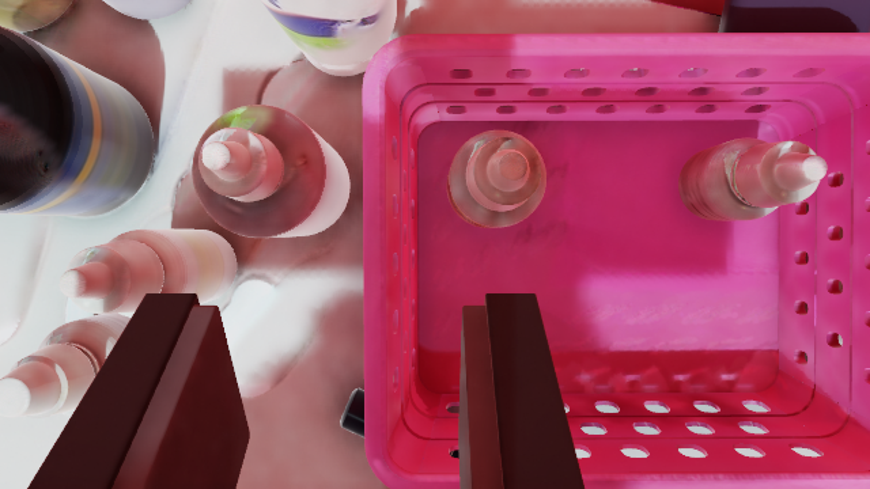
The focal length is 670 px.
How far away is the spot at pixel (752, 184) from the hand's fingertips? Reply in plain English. 14.2 cm.
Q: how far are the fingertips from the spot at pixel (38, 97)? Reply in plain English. About 13.0 cm.
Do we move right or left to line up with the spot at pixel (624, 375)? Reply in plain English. I'm going with right.
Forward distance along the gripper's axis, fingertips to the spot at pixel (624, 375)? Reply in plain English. 10.0 cm forward.
